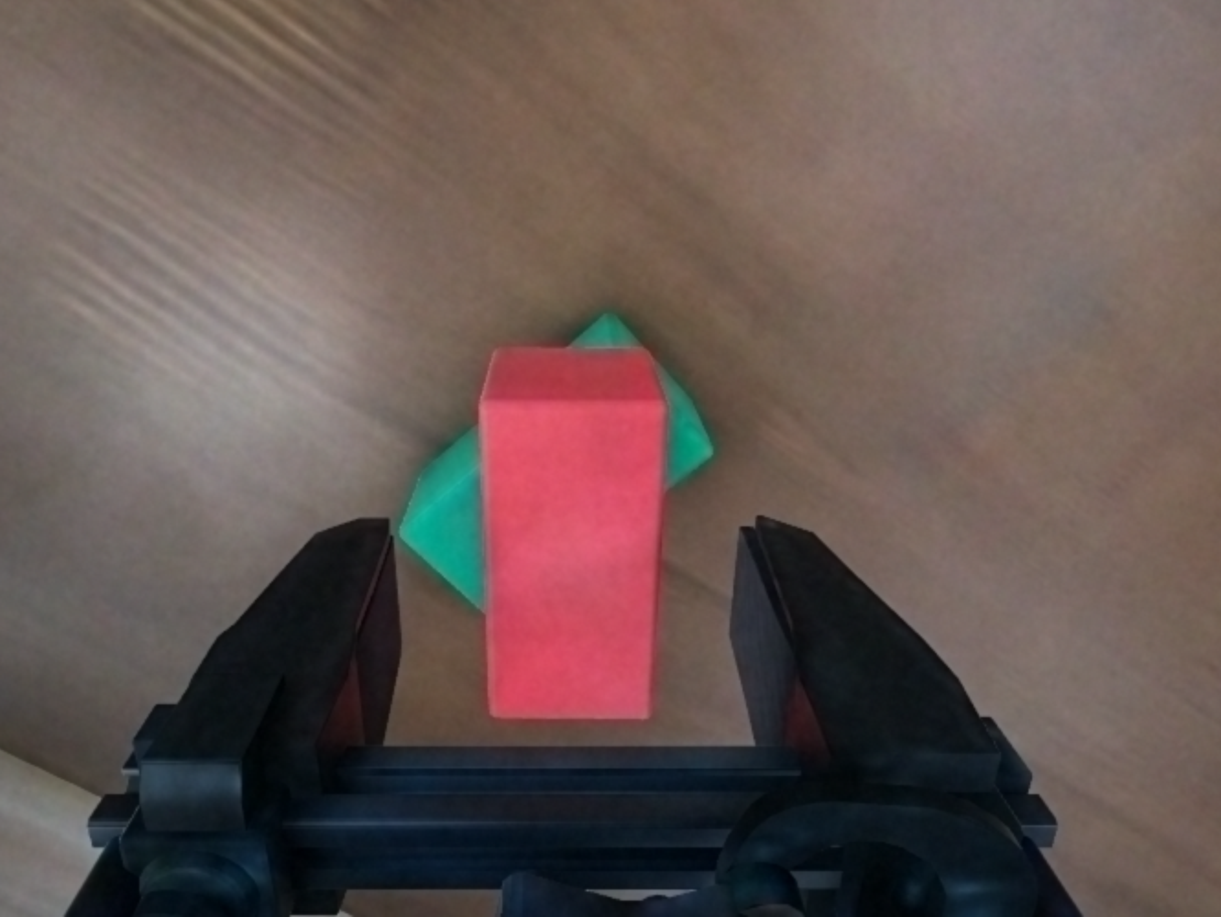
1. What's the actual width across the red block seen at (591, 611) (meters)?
0.029 meters
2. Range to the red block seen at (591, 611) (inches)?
5.1 inches
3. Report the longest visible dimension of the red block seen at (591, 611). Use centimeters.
6.6 centimeters
